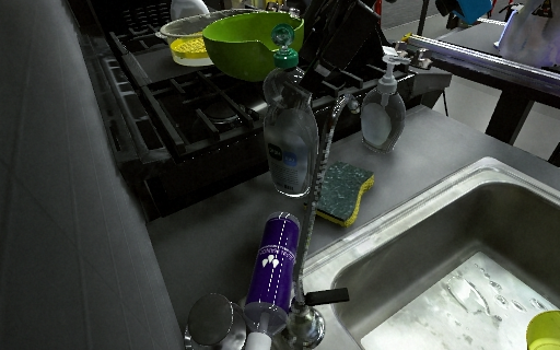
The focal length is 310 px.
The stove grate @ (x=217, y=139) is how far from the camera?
469 mm

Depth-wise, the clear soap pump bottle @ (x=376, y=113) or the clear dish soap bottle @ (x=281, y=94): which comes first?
the clear dish soap bottle

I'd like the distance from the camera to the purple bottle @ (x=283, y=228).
389 mm

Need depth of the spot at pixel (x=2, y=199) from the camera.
97 mm

